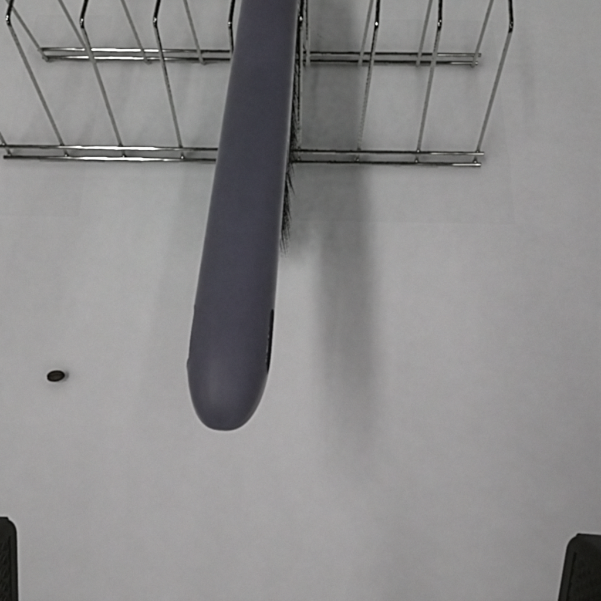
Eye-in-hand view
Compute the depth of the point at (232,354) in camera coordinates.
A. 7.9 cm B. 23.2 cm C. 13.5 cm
B

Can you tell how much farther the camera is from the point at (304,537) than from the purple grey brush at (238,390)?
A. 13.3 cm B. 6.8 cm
A

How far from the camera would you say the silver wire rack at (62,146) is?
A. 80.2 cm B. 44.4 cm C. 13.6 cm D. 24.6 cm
B

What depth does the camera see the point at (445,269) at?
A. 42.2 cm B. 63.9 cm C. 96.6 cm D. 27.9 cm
A

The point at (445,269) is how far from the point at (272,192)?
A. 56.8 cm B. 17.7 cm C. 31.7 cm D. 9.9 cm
B

